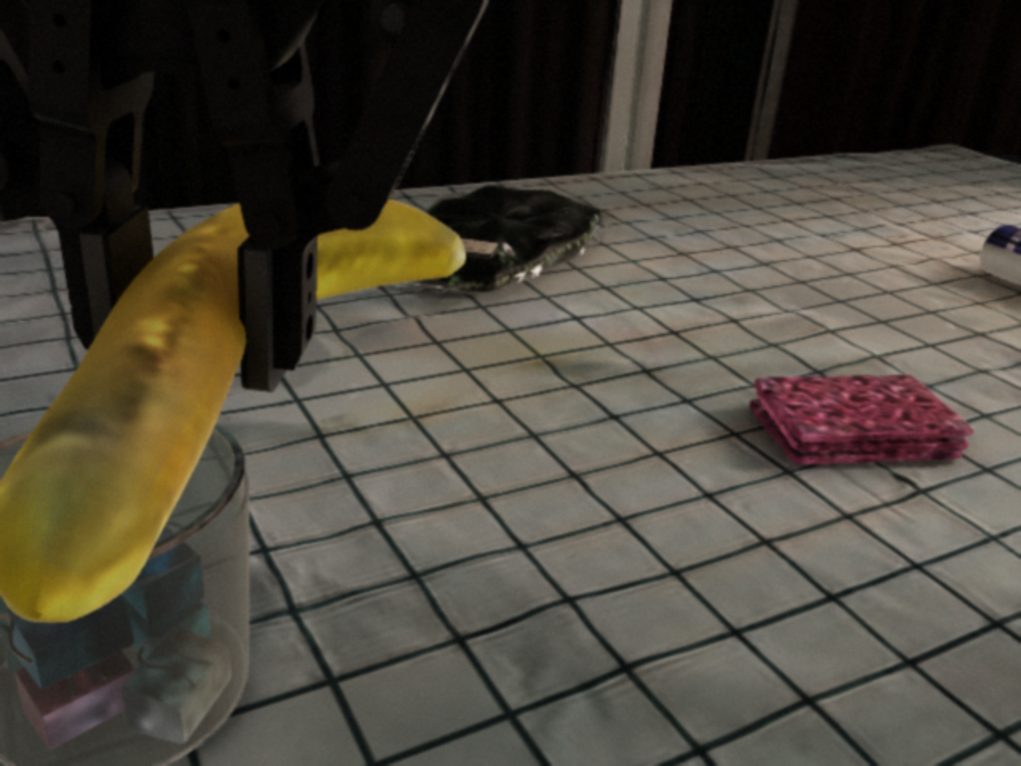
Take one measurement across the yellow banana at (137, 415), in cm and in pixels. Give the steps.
Actual size ≈ 2.9 cm
Opposite edges: (71, 376), (202, 454)
Size in pixels = sqrt((202 - 71)^2 + (454 - 376)^2) = 152 px
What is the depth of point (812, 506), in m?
0.428
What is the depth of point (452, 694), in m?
0.316
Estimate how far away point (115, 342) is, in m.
0.189
